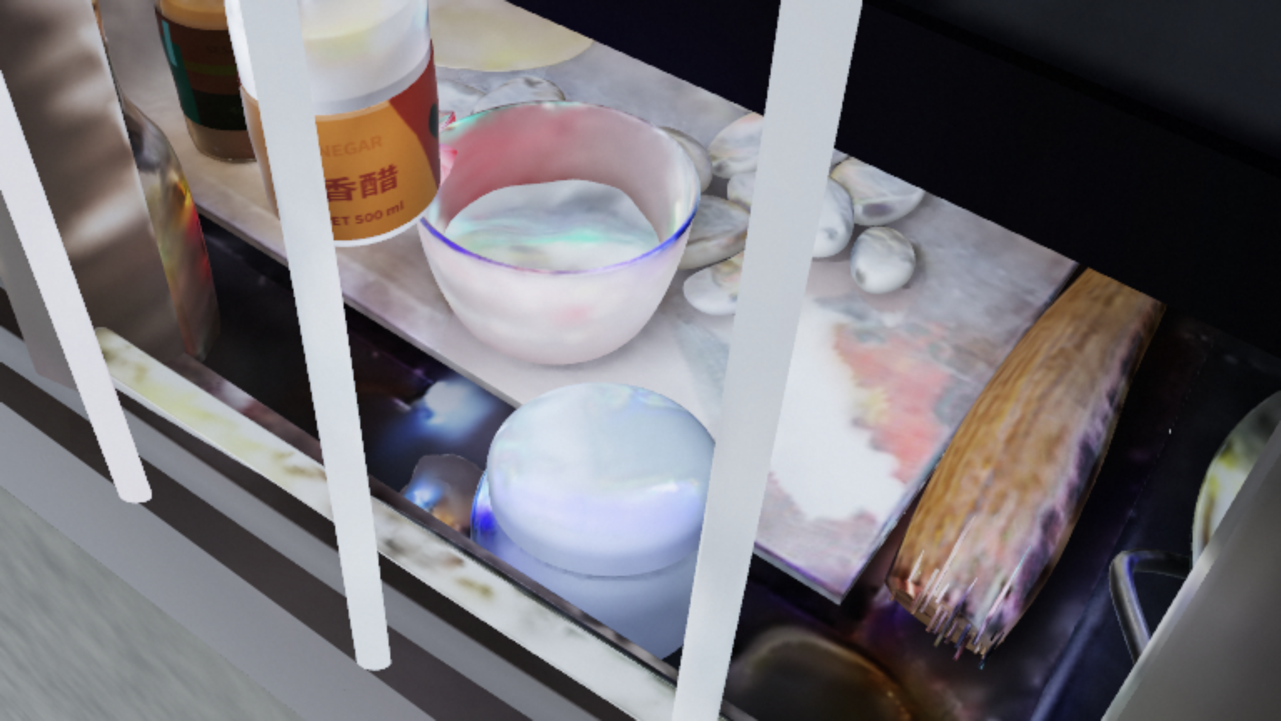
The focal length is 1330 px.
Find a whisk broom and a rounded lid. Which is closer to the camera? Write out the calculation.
Whisk broom: at (979, 506), depth: about 70.2 cm
Rounded lid: at (616, 464), depth: about 60.6 cm
Depths: 60.6 < 70.2
Answer: rounded lid
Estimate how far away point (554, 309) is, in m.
0.717
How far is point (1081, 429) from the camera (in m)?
0.746
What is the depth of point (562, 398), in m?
0.632
